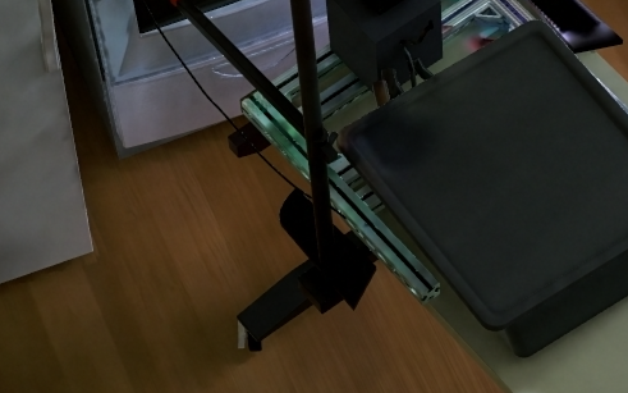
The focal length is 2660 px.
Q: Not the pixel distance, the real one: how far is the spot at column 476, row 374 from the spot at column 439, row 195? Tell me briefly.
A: My estimate is 93 centimetres.
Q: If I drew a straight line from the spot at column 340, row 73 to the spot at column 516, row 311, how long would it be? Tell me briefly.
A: It comes to 69 centimetres.
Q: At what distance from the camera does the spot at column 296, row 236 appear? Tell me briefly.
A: 448 centimetres from the camera.
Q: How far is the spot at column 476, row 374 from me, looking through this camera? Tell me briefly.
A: Maybe 517 centimetres.
